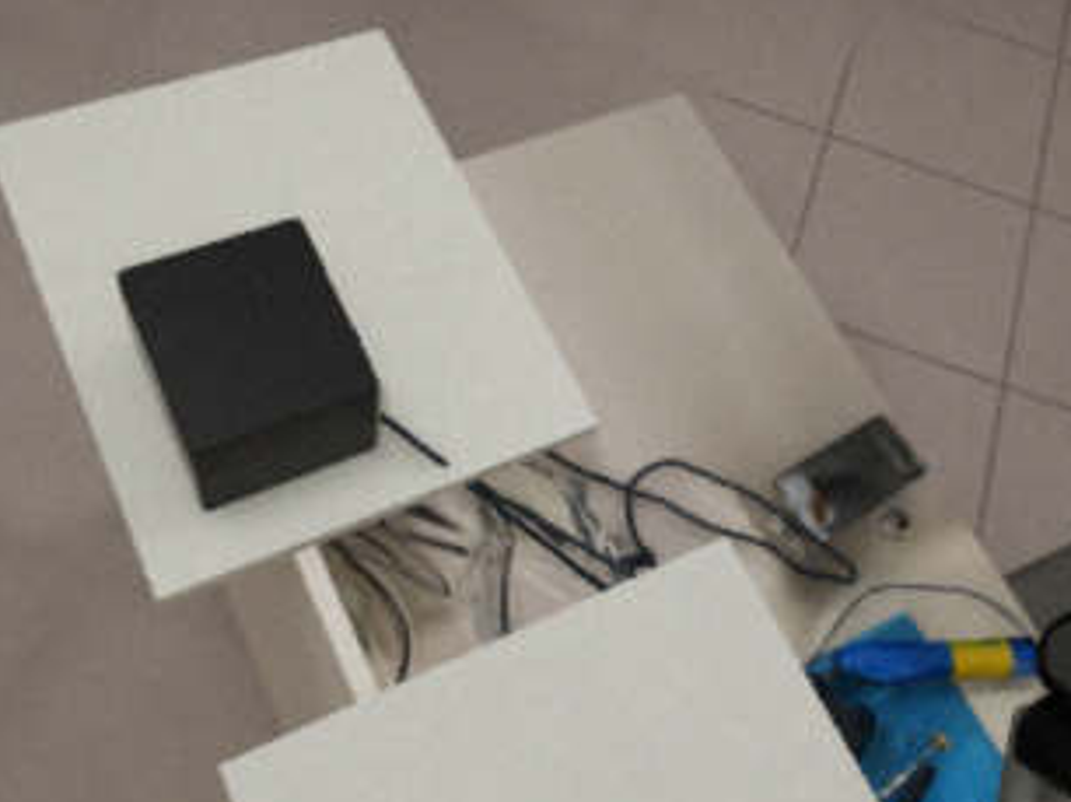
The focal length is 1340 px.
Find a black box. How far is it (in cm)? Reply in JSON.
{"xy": [302, 379], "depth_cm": 88.6}
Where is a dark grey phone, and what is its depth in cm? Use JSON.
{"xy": [869, 478], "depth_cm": 129.1}
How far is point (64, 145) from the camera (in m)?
1.058
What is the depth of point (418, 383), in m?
1.007
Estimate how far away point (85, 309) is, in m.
0.989
